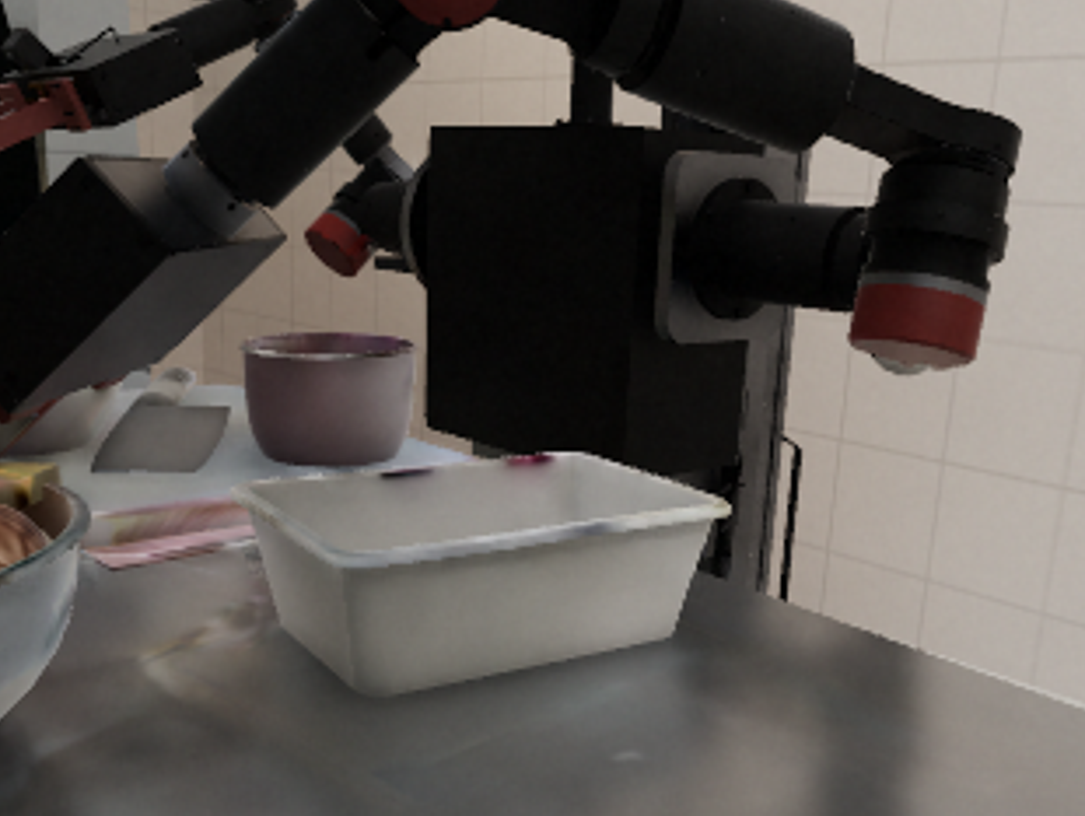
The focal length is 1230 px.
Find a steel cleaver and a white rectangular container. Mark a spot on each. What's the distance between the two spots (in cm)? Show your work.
Steel cleaver: at (180, 443), depth ≈ 90.0 cm
White rectangular container: at (435, 558), depth ≈ 52.2 cm
Offset in the image plane ≈ 24.4 cm
Depth offset = 90.0 - 52.2 = 37.8 cm
Straight-line distance = √(offset in the image plane² + depth offset²) = √(24.4² + 37.8²) = 45.0 cm
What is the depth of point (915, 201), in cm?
57.8
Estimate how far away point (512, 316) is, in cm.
115.1
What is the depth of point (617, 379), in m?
1.062
